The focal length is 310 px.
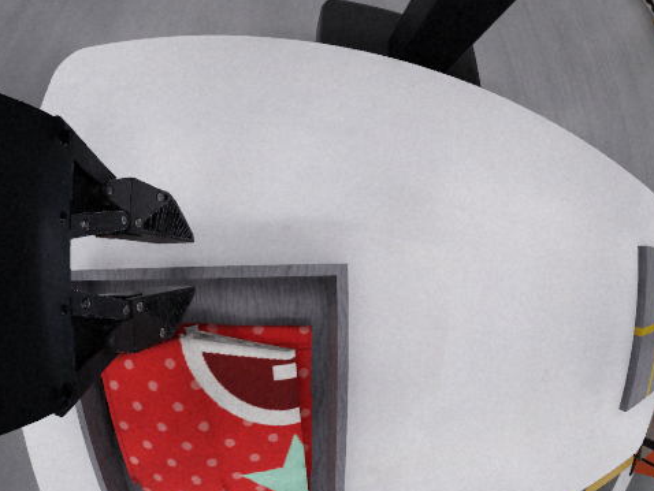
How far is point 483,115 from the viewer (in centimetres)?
29.8

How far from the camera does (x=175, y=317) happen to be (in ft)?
0.505

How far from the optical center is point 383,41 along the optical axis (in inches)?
33.06

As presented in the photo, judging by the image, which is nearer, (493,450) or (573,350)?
(493,450)

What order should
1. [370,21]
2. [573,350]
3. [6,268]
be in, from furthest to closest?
[370,21] > [573,350] > [6,268]

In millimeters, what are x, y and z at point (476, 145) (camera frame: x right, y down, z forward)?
(158, -107, 292)

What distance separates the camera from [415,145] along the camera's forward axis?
278 millimetres

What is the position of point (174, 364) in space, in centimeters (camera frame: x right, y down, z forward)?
(-11.2, 8.7, 19.8)

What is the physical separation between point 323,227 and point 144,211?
6.07 inches

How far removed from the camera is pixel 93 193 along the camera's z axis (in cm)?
9.4

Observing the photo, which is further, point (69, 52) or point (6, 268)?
point (69, 52)

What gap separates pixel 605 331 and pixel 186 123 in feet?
1.960

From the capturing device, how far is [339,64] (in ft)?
0.890

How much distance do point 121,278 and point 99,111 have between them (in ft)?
0.587

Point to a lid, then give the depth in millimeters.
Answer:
[649,300], 335 millimeters

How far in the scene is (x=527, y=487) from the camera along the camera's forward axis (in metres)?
0.287

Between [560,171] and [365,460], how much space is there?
408 mm

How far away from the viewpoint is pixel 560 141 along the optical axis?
12.76 inches
